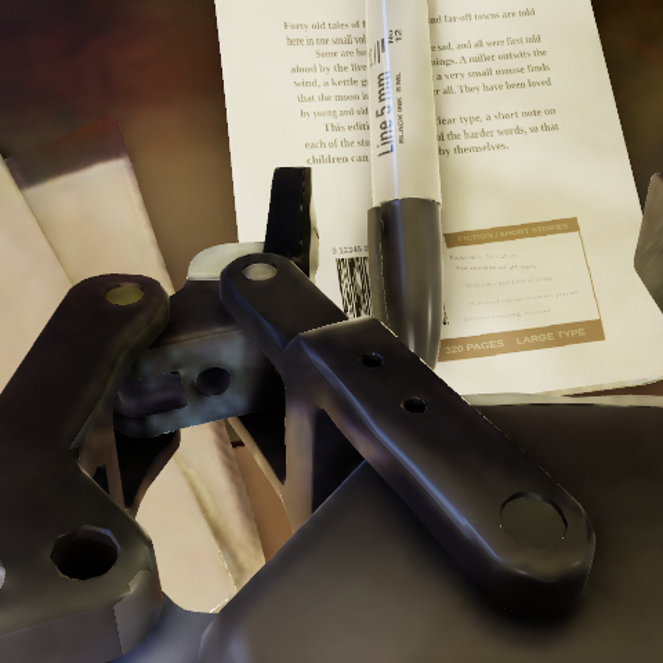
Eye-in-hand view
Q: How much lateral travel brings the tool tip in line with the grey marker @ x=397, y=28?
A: It's 0.3 in to the left.
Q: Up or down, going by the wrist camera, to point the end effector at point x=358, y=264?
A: Shift down, then it points at point x=358, y=264.
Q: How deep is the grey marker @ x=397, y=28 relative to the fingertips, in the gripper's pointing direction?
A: Looks like 4.1 in.
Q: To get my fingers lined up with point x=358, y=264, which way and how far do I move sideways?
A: About 0.8 in to the left.
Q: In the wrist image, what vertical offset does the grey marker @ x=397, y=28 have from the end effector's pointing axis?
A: Shift 0.4 in up to line up.
